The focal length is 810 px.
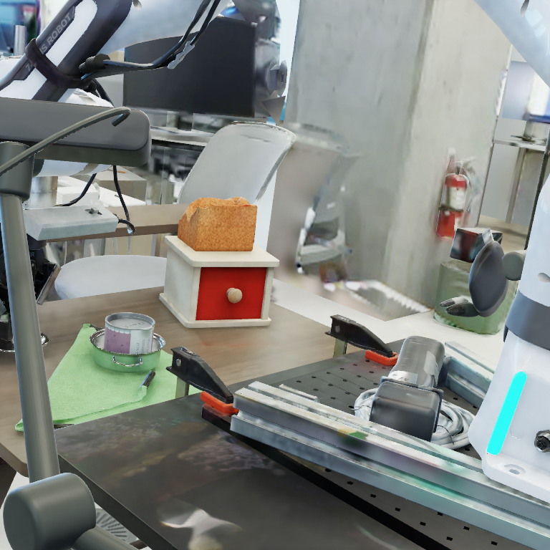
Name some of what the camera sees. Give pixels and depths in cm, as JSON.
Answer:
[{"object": "wooden box", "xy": [190, 293], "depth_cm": 124.0}, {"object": "steel pot", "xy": [140, 362], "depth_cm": 101.8}]

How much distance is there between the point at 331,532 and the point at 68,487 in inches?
12.45

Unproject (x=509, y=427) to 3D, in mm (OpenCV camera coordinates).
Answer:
(190, 124, 653)

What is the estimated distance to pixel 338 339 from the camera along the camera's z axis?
1033 mm

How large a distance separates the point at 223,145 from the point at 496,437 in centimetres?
192.7

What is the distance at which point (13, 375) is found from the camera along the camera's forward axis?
1.00 metres

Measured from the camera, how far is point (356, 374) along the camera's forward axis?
94.1cm

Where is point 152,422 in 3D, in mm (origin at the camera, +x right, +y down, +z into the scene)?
(-119, 143, 782)

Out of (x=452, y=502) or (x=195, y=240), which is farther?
(x=195, y=240)

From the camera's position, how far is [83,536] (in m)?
0.37

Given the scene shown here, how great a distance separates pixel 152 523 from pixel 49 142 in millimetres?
316

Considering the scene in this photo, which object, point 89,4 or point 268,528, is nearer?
point 268,528

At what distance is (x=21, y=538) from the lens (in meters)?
0.37

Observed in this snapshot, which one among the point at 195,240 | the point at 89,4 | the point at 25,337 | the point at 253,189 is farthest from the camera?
the point at 253,189

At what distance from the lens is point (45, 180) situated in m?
0.99

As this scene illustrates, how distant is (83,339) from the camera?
1.11 meters

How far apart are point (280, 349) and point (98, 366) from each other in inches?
11.23

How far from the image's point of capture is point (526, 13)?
0.60 metres
